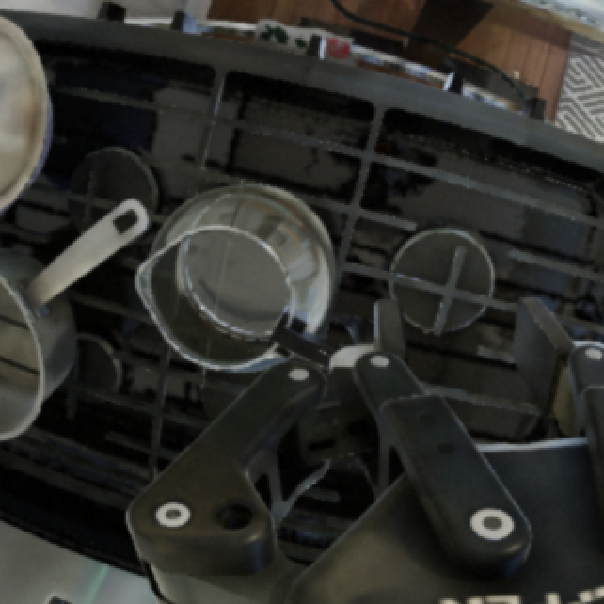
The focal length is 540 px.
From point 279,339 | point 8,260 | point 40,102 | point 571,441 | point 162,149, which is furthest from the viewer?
point 162,149

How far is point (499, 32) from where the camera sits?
123.4cm

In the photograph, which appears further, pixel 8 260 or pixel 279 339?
pixel 8 260

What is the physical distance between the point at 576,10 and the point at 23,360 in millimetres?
711

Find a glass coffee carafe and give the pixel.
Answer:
(232, 249)

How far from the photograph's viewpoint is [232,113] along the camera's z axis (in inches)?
20.68

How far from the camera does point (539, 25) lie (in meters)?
1.213

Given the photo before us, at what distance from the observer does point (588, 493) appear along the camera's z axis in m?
0.078

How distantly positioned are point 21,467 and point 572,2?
2.721ft

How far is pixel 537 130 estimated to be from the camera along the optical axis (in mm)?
439

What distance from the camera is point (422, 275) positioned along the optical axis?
1.709ft

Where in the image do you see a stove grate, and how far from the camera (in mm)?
(292, 63), 447 mm

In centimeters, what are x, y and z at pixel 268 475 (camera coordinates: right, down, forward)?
(-0.7, 3.4, 10.1)

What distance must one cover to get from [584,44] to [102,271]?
134.4cm

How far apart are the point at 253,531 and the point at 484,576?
3.4 cm

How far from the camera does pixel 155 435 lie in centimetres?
55.9

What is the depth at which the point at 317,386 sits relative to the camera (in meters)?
0.114

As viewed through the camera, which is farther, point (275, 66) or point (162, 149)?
point (162, 149)

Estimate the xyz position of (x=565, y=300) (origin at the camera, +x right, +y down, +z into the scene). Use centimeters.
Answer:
(28.8, 0.0, 54.2)
